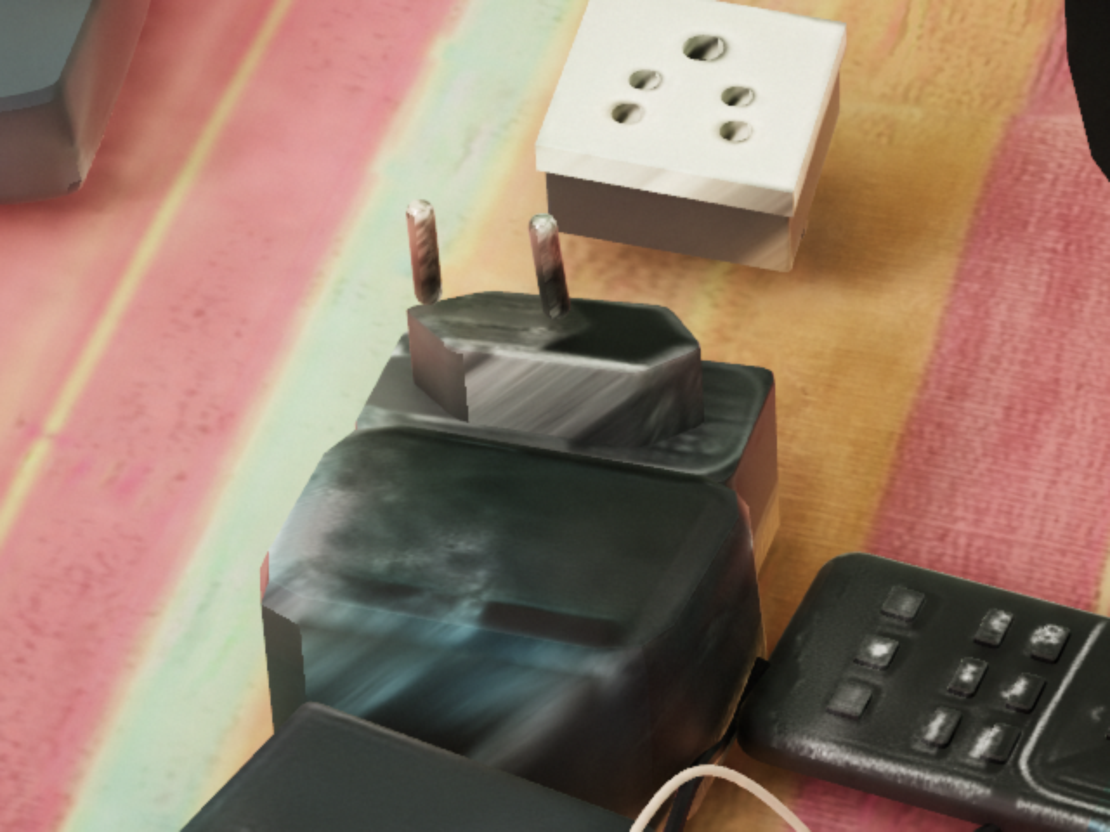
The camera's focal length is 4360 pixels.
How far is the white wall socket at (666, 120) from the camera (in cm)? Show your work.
True size: about 5.1 cm
Opposite edges: (551, 100), (828, 149)
Size in pixels = sqrt((828 - 551)^2 + (149 - 100)^2) = 281 px
Distance from the camera = focal length * true size / size in pixels = 4360 * 5.1 / 281 = 79.1 cm
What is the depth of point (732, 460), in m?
0.695
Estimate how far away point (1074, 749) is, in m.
0.676
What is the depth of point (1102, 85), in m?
0.251
